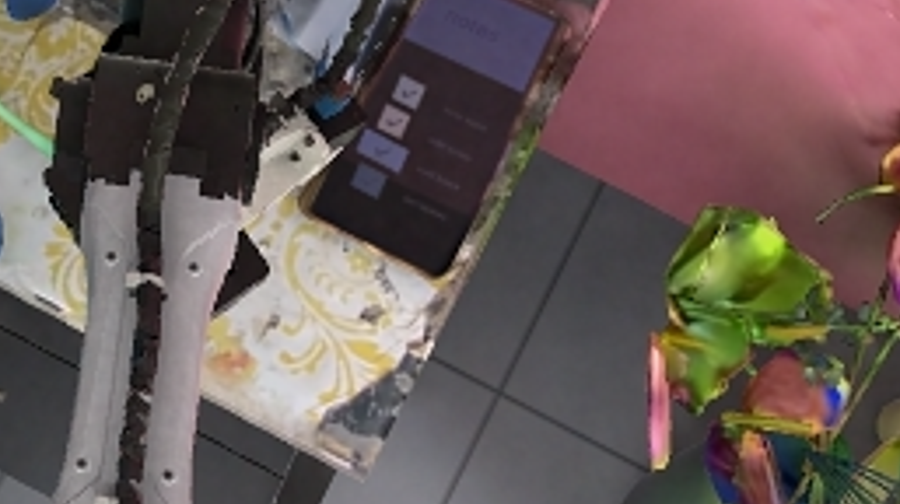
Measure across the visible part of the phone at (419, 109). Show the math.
Actual size ≈ 8.3 cm
Endpoints: (370, 84), (507, 155)
Apparent size = √((507 - 370)² + (155 - 84)²) = 154 px
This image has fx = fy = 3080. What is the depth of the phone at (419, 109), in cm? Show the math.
Depth = focal length × actual size / apparent size = 3080 × 8.3 / 154 = 166.0 cm
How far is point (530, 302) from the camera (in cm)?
237.1
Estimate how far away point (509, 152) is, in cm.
165.7
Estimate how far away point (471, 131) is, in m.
1.660
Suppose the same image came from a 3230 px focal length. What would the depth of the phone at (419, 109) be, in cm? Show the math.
Depth = focal length × actual size / apparent size = 3230 × 8.3 / 154 = 174.1 cm
